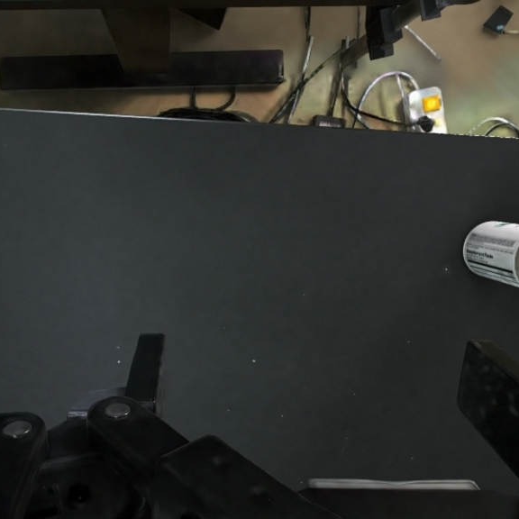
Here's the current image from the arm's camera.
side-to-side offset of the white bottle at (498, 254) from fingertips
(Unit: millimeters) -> I'd say 208mm right.
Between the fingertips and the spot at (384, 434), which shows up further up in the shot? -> In the shot, the fingertips appear further up.
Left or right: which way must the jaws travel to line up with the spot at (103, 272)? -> My answer: left.
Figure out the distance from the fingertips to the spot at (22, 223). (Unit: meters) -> 0.355m from the fingertips.
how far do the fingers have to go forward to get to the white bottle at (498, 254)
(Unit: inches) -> 10.4in along the approach axis.
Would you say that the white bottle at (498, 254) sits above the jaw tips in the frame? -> Yes.
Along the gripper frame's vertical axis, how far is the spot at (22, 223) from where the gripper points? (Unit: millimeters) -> Go 29mm down.
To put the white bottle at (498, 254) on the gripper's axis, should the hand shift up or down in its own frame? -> Move down.
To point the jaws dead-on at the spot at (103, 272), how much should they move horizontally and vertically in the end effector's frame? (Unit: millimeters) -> Move 114mm left and 72mm down.
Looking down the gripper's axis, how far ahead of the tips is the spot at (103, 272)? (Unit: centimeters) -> I'd say 30.2cm.
